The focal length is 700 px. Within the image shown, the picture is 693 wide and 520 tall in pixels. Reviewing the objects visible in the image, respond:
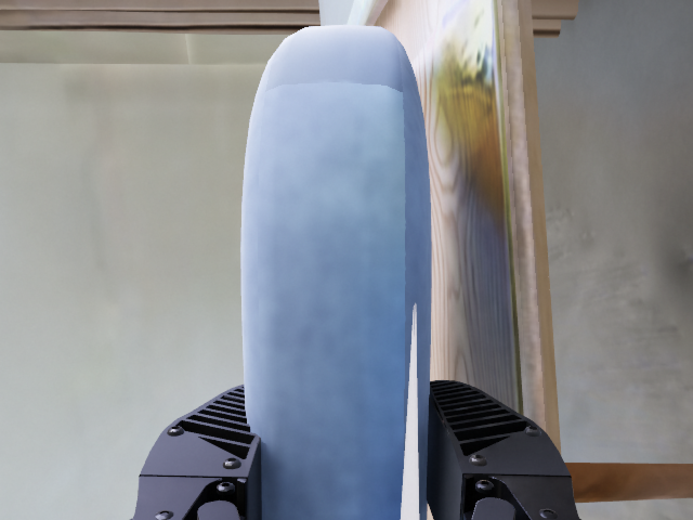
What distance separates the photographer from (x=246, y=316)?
16.2cm

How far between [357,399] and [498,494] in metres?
0.04

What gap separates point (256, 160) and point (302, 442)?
0.06 metres

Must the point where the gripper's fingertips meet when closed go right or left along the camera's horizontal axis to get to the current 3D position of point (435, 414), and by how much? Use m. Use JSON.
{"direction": "right", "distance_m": 0.021}

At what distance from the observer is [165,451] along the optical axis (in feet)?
0.50

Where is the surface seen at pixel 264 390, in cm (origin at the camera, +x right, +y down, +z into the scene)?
(-1.8, 2.9, 15.7)

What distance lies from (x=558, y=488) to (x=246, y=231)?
0.278ft

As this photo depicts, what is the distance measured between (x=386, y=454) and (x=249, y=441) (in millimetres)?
32

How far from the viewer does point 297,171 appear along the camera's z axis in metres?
0.15

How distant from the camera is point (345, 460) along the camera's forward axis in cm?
15.7

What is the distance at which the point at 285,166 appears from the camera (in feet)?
0.50

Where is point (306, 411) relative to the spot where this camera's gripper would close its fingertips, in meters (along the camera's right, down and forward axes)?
(-0.010, -0.012, -0.051)

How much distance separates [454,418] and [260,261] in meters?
0.06

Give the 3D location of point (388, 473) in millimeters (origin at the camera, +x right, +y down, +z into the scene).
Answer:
(9, 48, 158)

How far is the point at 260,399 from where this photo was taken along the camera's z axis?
0.16 meters

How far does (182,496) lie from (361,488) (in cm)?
4.3

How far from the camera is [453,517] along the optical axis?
152mm

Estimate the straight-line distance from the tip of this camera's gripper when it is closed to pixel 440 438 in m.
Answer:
0.04

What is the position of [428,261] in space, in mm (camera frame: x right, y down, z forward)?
(20, 0, 169)

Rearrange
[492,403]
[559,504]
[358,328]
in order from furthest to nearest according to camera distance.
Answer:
[492,403], [358,328], [559,504]

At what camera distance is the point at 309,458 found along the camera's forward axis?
0.16 metres

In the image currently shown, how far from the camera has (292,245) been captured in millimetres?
150

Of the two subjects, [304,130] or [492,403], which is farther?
[492,403]

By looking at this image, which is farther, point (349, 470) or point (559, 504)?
point (349, 470)

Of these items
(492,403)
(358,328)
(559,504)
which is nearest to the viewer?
(559,504)

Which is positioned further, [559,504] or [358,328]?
[358,328]
